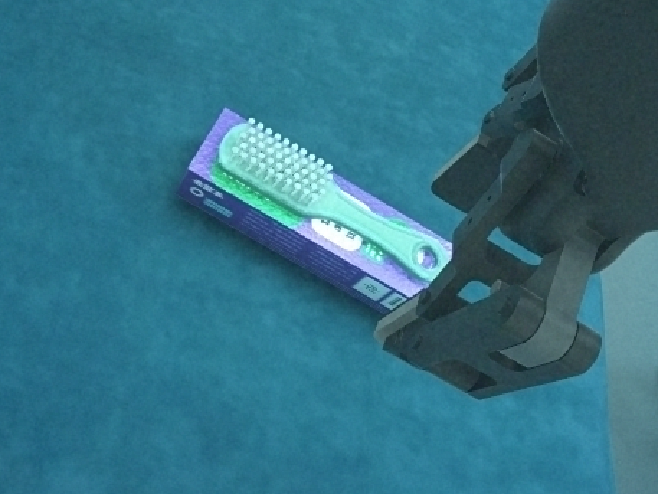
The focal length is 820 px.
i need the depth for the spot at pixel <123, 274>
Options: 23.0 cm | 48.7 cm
48.7 cm
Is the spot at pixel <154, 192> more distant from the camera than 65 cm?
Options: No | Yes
No
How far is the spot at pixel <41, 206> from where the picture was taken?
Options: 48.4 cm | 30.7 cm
48.4 cm
